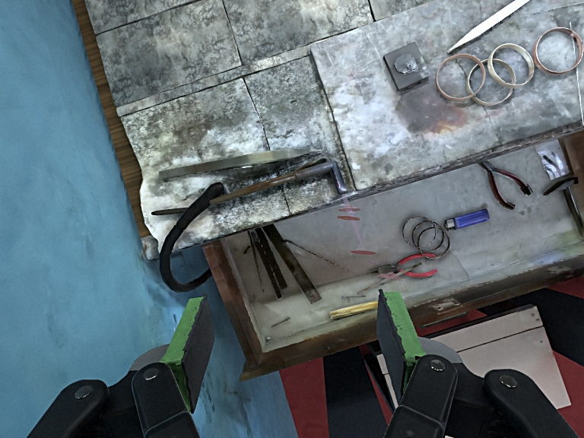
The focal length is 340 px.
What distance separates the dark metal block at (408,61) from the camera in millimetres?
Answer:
463 mm
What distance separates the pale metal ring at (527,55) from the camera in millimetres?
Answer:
459 mm
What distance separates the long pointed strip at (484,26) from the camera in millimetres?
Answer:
461 mm
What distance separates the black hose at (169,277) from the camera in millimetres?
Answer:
506 mm
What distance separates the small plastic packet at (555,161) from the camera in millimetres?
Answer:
654 mm
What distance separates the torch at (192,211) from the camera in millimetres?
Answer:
487 mm
